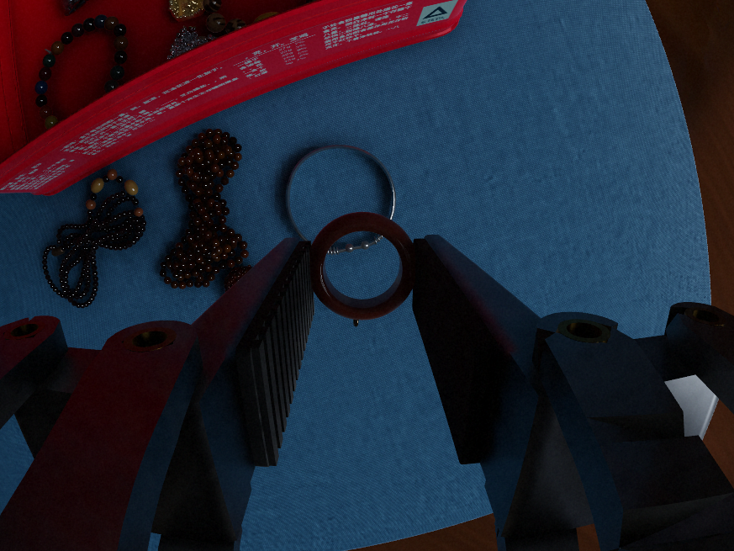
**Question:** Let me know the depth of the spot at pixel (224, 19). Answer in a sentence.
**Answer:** The z-distance from the camera to the spot at pixel (224, 19) is 165 millimetres.

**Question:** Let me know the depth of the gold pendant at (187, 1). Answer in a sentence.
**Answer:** The z-distance from the camera to the gold pendant at (187, 1) is 164 millimetres.

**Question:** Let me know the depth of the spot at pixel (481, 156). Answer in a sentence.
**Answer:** The z-distance from the camera to the spot at pixel (481, 156) is 191 millimetres.

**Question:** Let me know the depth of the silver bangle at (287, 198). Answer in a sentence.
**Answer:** The z-distance from the camera to the silver bangle at (287, 198) is 186 millimetres.

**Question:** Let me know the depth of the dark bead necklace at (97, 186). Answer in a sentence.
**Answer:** The z-distance from the camera to the dark bead necklace at (97, 186) is 179 millimetres.

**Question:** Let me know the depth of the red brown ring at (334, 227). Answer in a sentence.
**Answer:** The z-distance from the camera to the red brown ring at (334, 227) is 103 millimetres.

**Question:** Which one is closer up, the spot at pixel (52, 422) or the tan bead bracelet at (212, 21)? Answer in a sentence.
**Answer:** Between the tan bead bracelet at (212, 21) and the spot at pixel (52, 422), the nearer to the camera turns out to be the spot at pixel (52, 422).

